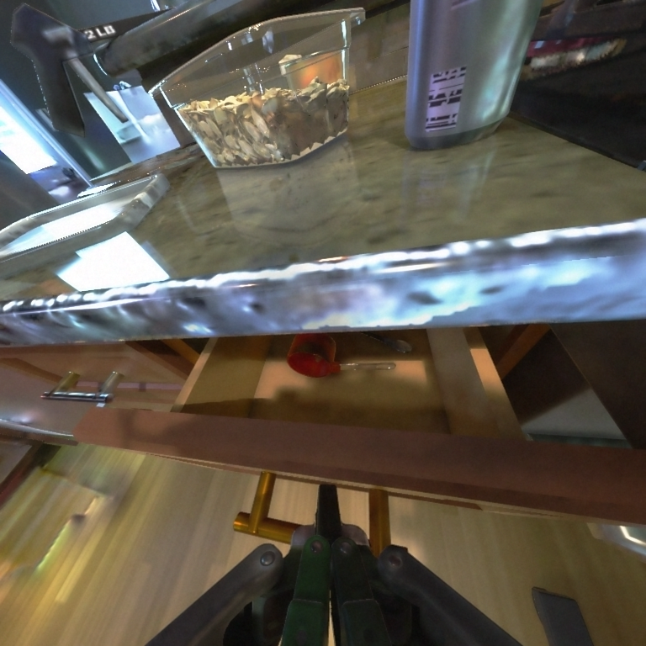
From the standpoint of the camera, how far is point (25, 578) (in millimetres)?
803

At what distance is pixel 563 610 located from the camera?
0.46 metres

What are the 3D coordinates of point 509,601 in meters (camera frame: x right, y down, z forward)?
(0.478, 0.715, 0.542)

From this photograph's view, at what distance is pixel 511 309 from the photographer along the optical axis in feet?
0.24

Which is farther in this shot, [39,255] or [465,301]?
[39,255]

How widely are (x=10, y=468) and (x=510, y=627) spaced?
1882 mm

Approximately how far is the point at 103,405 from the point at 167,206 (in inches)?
63.99

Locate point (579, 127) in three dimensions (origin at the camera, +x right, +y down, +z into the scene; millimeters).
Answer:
(120, -91, 99)

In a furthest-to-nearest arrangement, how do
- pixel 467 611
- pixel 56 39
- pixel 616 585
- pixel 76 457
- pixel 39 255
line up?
pixel 76 457
pixel 616 585
pixel 56 39
pixel 39 255
pixel 467 611

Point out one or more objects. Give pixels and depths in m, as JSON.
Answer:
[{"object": "red measuring cup", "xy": [315, 343], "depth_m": 0.226}]

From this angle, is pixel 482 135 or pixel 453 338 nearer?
pixel 482 135

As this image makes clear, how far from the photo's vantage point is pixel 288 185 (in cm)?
14.9

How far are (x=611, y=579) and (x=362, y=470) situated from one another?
102.0cm

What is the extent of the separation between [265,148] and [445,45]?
5.39 inches

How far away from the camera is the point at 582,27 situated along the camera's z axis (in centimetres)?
15.0

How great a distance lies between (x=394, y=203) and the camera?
96 millimetres

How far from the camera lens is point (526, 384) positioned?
0.17m

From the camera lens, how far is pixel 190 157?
0.31 meters
